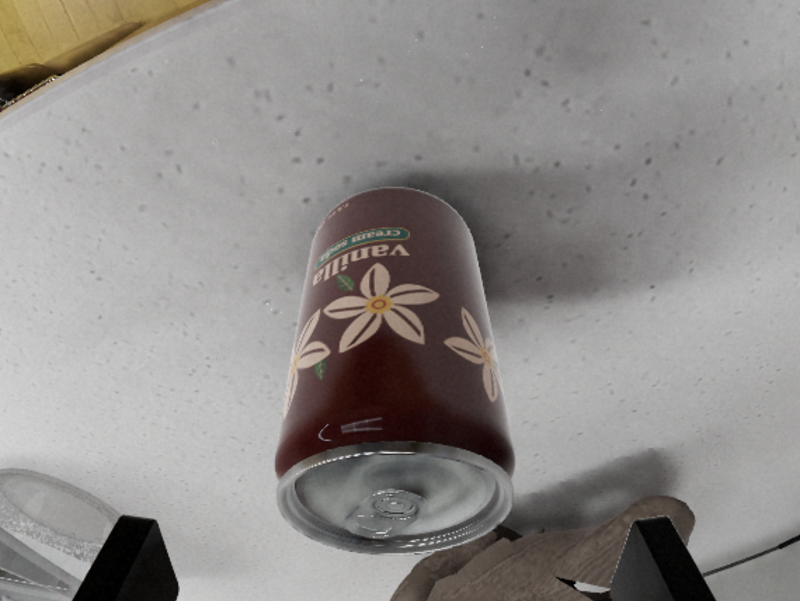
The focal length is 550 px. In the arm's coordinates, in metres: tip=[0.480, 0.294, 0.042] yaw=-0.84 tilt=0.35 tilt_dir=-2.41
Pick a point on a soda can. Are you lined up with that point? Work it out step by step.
Soda can: pixel (390, 475)
Spot straight below the gripper: (393, 469)
Offset right in the image ≈ 0.000 m
Offset up in the image ≈ -0.001 m
Image right, in the arm's axes = (cos(yaw), sin(yaw)) = (cos(-0.84), sin(-0.84)) = (0.667, -0.745)
Image up, in the arm's axes = (-sin(yaw), cos(yaw)) = (0.745, 0.667)
Move = offset right * image right + offset up * image up = 0.000 * (0.667, -0.745) + (-0.001) * (0.745, 0.667) = (-0.001, -0.001) m
New position = tip + move = (0.480, 0.294) + (-0.001, -0.001) = (0.479, 0.293) m
Distance to move = sqrt((-0.001)^2 + (-0.001)^2) = 0.001 m
Lined up (within 0.02 m)? 0.001 < 0.02, so yes
